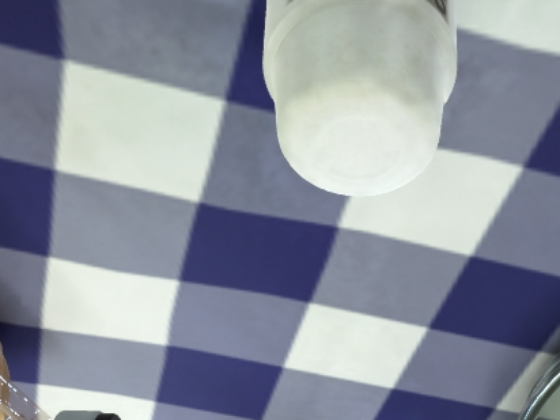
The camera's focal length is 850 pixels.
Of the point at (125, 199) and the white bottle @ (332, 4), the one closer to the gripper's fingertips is the white bottle @ (332, 4).
